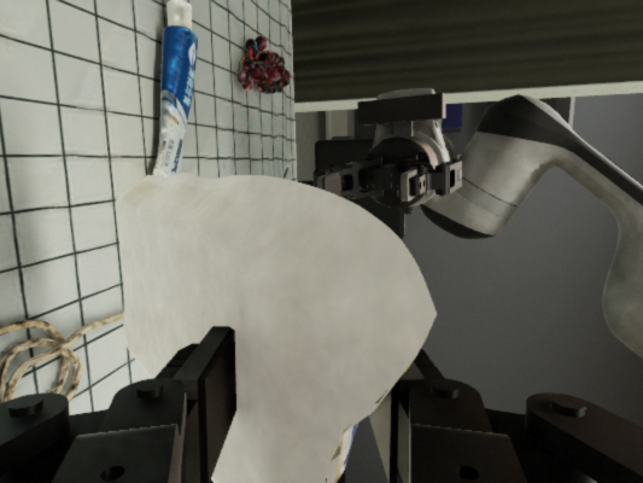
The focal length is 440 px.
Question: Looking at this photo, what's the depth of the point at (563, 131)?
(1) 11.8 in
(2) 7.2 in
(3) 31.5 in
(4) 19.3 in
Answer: 4

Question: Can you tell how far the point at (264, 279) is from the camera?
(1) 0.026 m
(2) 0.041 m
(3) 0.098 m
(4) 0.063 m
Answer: 3

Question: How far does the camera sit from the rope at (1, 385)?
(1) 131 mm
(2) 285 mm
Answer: 2

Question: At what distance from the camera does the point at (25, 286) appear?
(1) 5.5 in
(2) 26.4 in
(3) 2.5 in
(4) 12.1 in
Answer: 4

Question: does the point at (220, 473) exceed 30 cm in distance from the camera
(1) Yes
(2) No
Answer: 2

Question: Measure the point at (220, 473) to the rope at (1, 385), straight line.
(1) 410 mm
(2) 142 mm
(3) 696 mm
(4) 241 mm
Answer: 4

